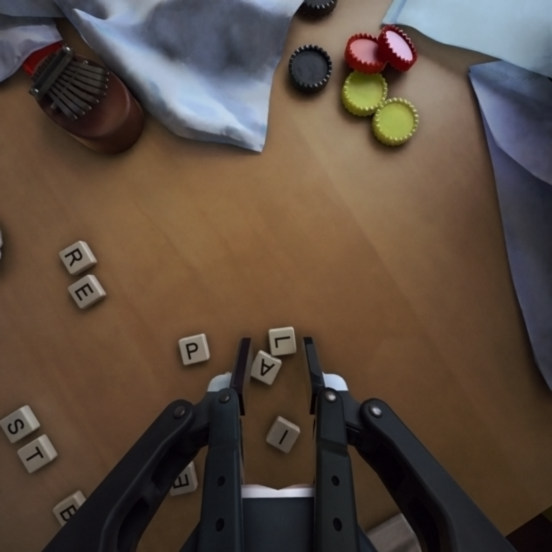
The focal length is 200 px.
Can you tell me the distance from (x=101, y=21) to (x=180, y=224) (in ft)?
0.416

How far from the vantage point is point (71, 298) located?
145mm

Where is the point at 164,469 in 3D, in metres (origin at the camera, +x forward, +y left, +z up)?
(0.086, 0.049, -0.084)

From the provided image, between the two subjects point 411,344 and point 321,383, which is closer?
point 321,383

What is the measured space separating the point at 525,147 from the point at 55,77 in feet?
1.058

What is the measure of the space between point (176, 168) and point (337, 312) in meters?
0.163

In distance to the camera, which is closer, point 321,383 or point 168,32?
point 321,383

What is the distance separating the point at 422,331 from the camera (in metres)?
0.148

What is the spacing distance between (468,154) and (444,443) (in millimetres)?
220

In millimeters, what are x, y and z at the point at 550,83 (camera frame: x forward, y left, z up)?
(151, -212, 148)

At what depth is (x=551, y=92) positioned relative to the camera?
0.491 ft

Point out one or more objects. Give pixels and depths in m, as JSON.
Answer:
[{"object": "black disc", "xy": [312, 79], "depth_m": 0.145}, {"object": "red disc", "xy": [398, 49], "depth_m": 0.140}, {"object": "yellow disc", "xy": [365, 95], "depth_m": 0.146}, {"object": "thumb piano", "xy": [112, 123], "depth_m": 0.131}]

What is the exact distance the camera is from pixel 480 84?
150mm

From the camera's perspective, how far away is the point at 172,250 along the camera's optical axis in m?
0.147

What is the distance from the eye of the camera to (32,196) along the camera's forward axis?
0.479ft

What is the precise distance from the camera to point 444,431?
0.481 feet

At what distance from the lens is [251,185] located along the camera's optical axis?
0.148 meters

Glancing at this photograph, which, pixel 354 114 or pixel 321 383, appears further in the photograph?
pixel 354 114
